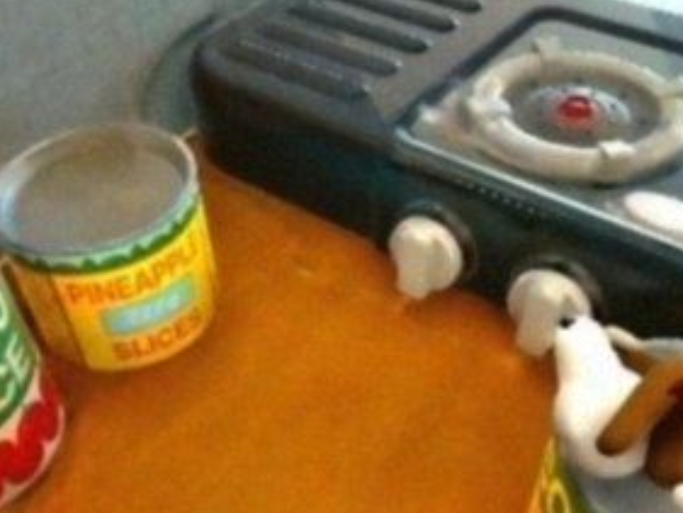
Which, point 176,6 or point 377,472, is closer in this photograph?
point 377,472

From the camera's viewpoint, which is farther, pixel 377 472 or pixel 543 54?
pixel 543 54

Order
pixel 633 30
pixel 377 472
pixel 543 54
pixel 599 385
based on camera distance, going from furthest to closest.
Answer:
pixel 633 30 > pixel 543 54 > pixel 377 472 > pixel 599 385

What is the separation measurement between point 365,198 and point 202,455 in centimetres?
11.9

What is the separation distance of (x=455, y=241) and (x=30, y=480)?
6.36 inches

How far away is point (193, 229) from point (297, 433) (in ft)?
0.247

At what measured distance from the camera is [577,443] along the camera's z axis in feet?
0.502

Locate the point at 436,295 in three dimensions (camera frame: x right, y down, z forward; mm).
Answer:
(36, 15, 294)

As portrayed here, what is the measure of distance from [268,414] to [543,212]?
0.114 m

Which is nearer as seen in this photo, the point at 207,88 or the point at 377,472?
the point at 377,472

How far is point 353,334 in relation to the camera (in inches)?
11.02

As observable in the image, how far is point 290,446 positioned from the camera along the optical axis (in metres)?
0.244

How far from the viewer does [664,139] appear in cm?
28.1

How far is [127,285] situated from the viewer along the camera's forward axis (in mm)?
243

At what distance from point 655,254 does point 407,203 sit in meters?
0.088

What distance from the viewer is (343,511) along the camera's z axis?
226mm

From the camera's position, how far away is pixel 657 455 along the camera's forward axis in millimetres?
147

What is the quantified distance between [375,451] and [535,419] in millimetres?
55

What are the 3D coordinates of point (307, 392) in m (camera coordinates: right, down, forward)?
(-0.012, 0.047, 0.260)

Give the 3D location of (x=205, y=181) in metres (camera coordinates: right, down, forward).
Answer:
(-0.061, -0.033, 0.352)

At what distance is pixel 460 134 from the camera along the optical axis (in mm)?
300

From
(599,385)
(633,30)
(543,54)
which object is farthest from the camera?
(633,30)

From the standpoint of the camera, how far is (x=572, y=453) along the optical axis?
0.157 m
